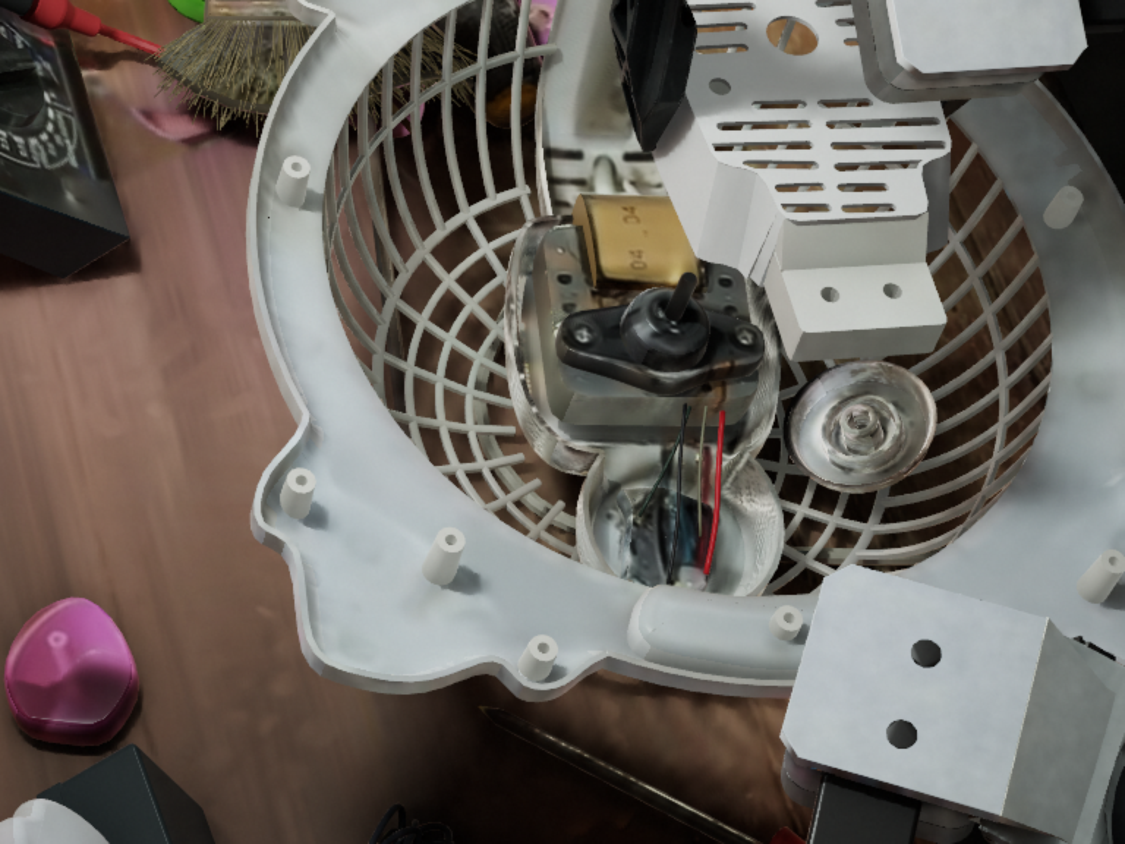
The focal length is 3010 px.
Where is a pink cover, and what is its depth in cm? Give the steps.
Position in the image: (79, 655)
Endpoints: (71, 597), (71, 743)
Apparent span = 743 - 597 = 146 px
True span ~ 4.4 cm
Distance = focal length * true span / apparent span = 3010 * 4.4 / 146 = 90.7 cm
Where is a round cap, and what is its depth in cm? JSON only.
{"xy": [866, 418], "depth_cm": 89.4}
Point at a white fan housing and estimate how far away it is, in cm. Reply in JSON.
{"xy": [403, 572], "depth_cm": 76.3}
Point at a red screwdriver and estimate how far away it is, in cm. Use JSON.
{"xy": [531, 733], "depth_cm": 85.9}
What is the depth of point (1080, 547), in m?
0.816
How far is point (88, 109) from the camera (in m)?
0.956
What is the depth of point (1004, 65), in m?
0.677
